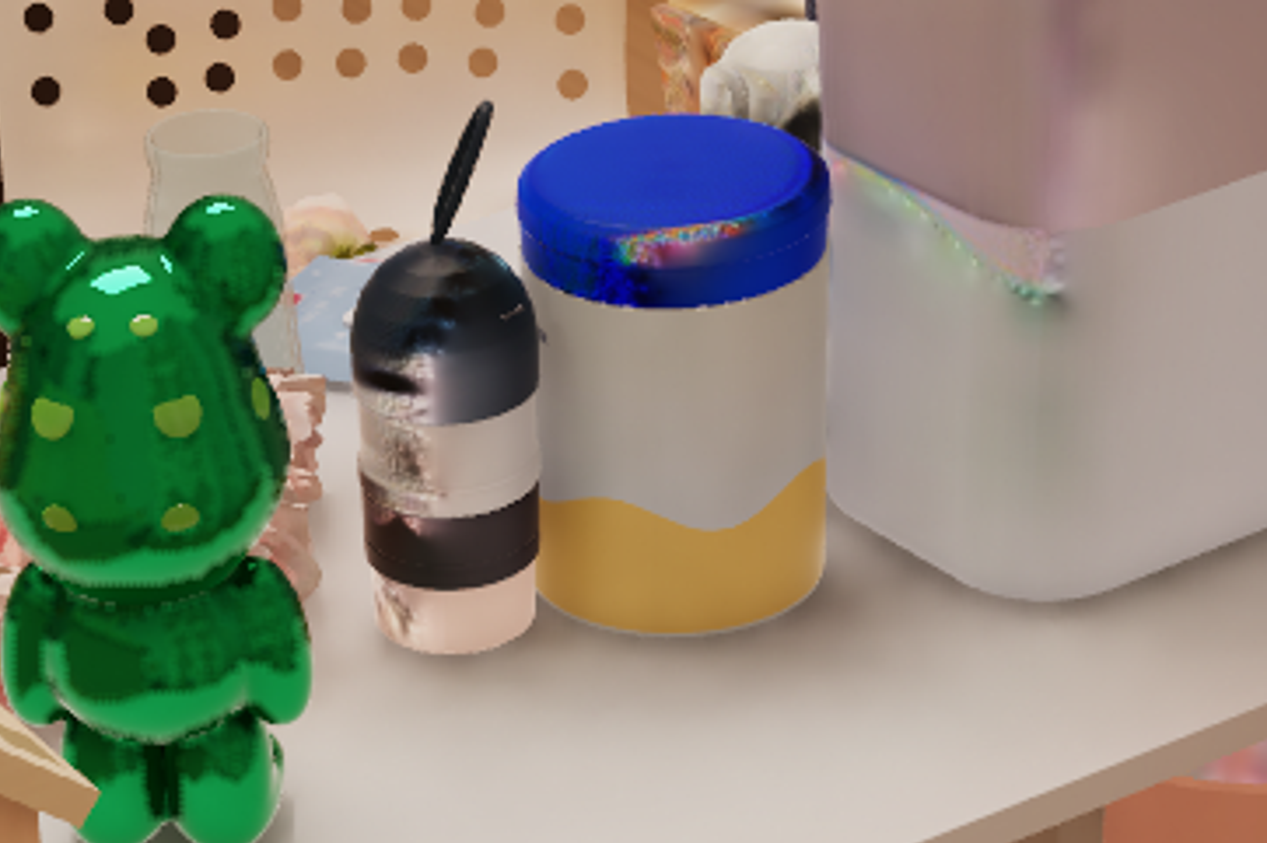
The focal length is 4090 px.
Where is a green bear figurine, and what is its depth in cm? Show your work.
Location: (176, 711)
Opposite edges: (11, 534), (272, 516)
Size in the image = sqrt((272 - 11)**2 + (534 - 516)**2) = 262 px
Real size ~ 9.6 cm
Depth = focal length * real size / size in the image = 4090 * 9.6 / 262 = 149.9 cm
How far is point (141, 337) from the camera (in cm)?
146.5
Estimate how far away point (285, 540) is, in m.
1.731
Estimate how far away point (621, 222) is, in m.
1.645
